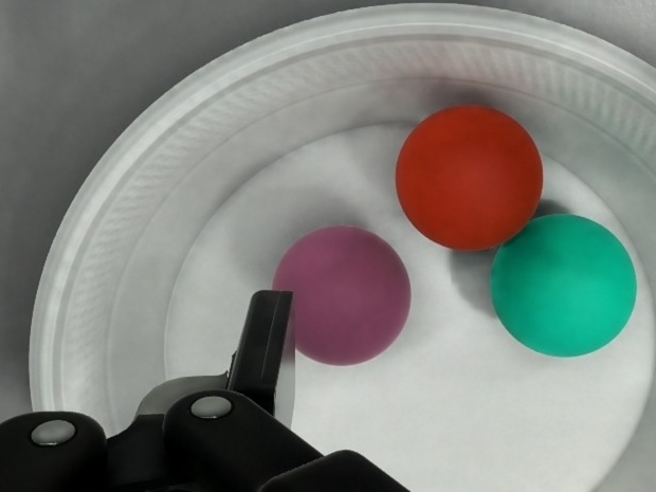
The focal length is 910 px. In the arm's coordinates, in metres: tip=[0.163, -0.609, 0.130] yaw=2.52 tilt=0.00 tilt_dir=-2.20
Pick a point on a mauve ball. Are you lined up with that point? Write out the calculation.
Mauve ball: at (336, 262)
Where the gripper would land: (480, 208)
Gap right in the picture: about -0.036 m
Gap up in the picture: about -0.018 m
Picture right, in the arm's axes = (cos(yaw), sin(yaw)) = (cos(2.52), sin(2.52)) = (-0.813, 0.582)
Picture up, in the arm's axes = (-sin(yaw), cos(yaw)) = (-0.582, -0.813)
Move = gap right * picture right + gap up * picture up = -0.036 * (-0.813, 0.582) + (-0.018) * (-0.582, -0.813) = (0.040, -0.006) m
New position = tip + move = (0.163, -0.609) + (0.040, -0.006) = (0.203, -0.615) m
Distance to move = sqrt(0.040^2 + (-0.006)^2) = 0.040 m
Lined up (within 0.02 m)? 0.040 >= 0.02, so no
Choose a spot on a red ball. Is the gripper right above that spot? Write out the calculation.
Red ball: at (489, 169)
Where the gripper would land: (480, 208)
Gap right in the picture: about 0.002 m
Gap up in the picture: about 0.009 m
Picture right, in the arm's axes = (cos(yaw), sin(yaw)) = (cos(2.52), sin(2.52)) = (-0.813, 0.582)
Picture up, in the arm's axes = (-sin(yaw), cos(yaw)) = (-0.582, -0.813)
Move = gap right * picture right + gap up * picture up = 0.002 * (-0.813, 0.582) + 0.009 * (-0.582, -0.813) = (-0.007, -0.006) m
New position = tip + move = (0.163, -0.609) + (-0.007, -0.006) = (0.156, -0.615) m
Distance to move = sqrt((-0.007)^2 + (-0.006)^2) = 0.009 m
Lined up (within 0.02 m)? 0.009 < 0.02, so yes
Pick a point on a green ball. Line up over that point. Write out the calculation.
Green ball: at (549, 289)
Where the gripper would land: (480, 208)
Gap right in the picture: about 0.019 m
Gap up in the picture: about -0.023 m
Picture right, in the arm's axes = (cos(yaw), sin(yaw)) = (cos(2.52), sin(2.52)) = (-0.813, 0.582)
Picture up, in the arm's axes = (-sin(yaw), cos(yaw)) = (-0.582, -0.813)
Move = gap right * picture right + gap up * picture up = 0.019 * (-0.813, 0.582) + (-0.023) * (-0.582, -0.813) = (-0.002, 0.030) m
New position = tip + move = (0.163, -0.609) + (-0.002, 0.030) = (0.161, -0.579) m
Distance to move = sqrt((-0.002)^2 + 0.030^2) = 0.030 m
Lined up before the move (within 0.02 m)? 0.030 >= 0.02, so no
